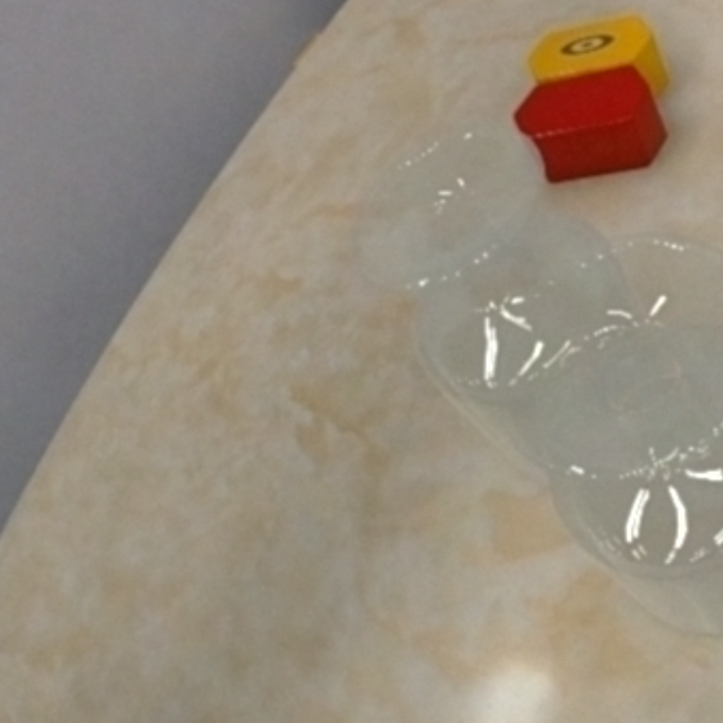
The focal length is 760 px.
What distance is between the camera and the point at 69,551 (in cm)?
39.1

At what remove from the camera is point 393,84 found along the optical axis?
0.457 metres

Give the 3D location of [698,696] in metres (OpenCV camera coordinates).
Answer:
(0.095, 0.101, 0.191)

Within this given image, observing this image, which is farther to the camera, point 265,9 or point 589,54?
point 265,9

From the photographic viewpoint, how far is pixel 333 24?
561 mm

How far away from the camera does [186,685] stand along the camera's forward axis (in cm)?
29.9

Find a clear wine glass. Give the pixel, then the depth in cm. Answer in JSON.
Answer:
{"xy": [606, 350], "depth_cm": 14.0}

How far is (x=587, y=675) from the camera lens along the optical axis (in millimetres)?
215

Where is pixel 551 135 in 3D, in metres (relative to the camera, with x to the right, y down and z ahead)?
(0.080, -0.096, 0.303)

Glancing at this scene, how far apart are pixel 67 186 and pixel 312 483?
0.323m

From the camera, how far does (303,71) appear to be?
0.540m

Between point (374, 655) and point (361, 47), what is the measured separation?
41.5cm

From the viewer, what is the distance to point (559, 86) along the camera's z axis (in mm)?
316

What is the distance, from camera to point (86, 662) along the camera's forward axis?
0.339 metres

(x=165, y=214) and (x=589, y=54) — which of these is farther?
(x=165, y=214)

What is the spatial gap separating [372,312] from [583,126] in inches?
5.09

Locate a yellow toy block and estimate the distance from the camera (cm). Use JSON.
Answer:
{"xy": [602, 54], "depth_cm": 31.1}

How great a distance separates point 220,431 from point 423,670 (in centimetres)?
16.9
